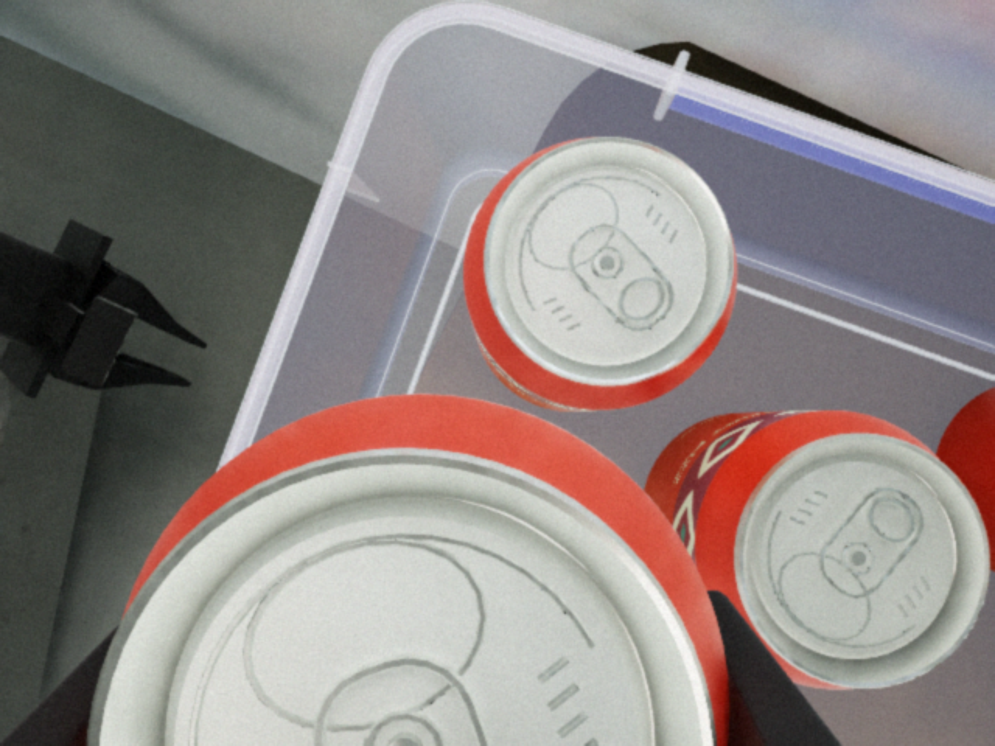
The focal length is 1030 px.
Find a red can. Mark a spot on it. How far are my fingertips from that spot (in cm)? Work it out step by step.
Where the fingertips would meet: at (432, 628), depth ~ 13.0 cm
Red can: at (572, 296), depth ~ 22.8 cm
Ahead = object depth - fingertip depth = 22.8 - 13.0 = 9.8 cm
Right of the fingertips ~ 2.5 cm
Down from the fingertips ~ -4.9 cm
Straight-line distance = sqrt(ahead**2 + right**2 + down**2) = sqrt(9.8**2 + 2.5**2 + (-4.9)**2) = 11.2 cm
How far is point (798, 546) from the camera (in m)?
0.23
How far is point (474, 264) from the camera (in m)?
0.24
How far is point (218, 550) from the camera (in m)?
0.09
